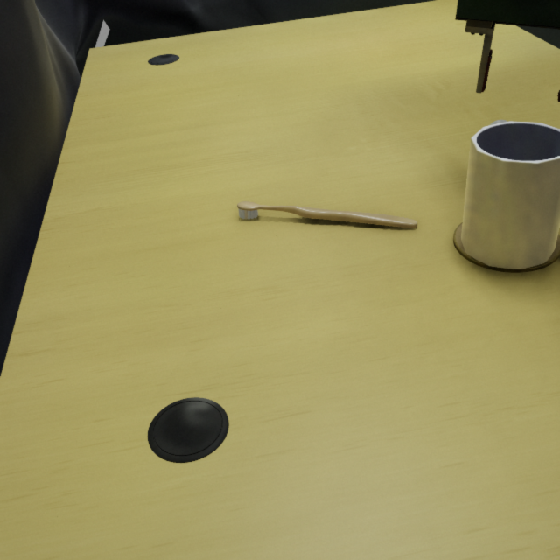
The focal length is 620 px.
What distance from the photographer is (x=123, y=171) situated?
801 millimetres

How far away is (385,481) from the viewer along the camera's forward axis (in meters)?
0.401

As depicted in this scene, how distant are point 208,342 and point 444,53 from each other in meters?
0.768

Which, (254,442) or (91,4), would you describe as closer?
(254,442)

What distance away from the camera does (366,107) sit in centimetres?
90.0

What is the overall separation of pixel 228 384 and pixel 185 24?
4.094 feet

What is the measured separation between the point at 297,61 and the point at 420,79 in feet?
0.767

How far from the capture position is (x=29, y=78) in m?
0.767

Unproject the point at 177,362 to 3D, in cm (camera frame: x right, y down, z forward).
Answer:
(-8.4, 6.7, 50.7)

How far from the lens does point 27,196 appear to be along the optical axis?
2.431ft

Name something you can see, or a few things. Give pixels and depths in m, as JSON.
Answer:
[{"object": "white mug", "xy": [524, 171], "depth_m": 0.500}, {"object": "wooden toothbrush", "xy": [247, 209], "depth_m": 0.668}, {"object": "round coaster", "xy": [456, 243], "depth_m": 0.598}]

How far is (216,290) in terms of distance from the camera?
580 mm

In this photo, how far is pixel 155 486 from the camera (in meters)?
0.414

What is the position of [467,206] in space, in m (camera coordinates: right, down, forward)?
(0.171, -0.066, 0.565)

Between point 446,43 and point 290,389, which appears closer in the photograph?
point 290,389

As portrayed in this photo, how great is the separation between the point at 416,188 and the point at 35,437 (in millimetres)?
466

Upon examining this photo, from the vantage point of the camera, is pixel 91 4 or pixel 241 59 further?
pixel 91 4

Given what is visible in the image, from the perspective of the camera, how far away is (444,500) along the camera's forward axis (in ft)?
1.268
